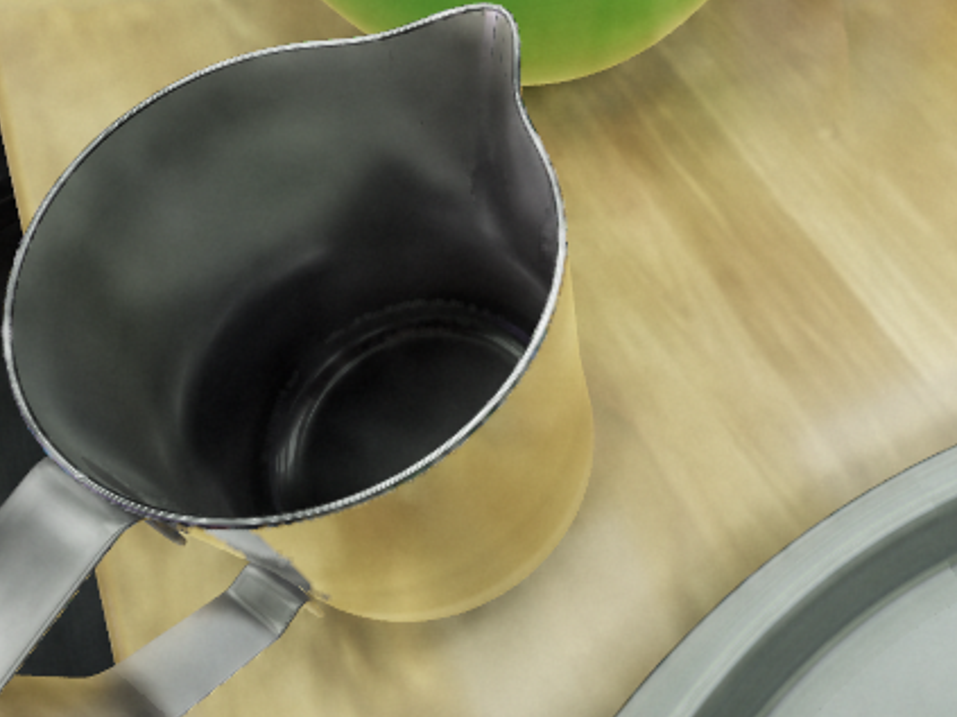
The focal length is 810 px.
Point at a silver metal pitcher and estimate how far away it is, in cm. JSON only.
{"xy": [283, 254], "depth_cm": 15.1}
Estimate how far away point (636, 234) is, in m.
0.197
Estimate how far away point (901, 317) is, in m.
0.181
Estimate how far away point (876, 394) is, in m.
0.173
